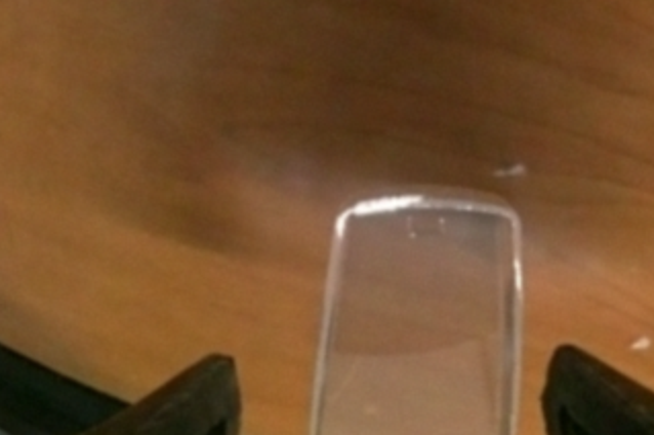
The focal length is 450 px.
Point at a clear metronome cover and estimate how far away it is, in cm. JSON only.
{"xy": [454, 356], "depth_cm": 12.9}
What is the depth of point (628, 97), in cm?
9.4
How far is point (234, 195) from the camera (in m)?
0.109
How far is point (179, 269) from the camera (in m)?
0.121
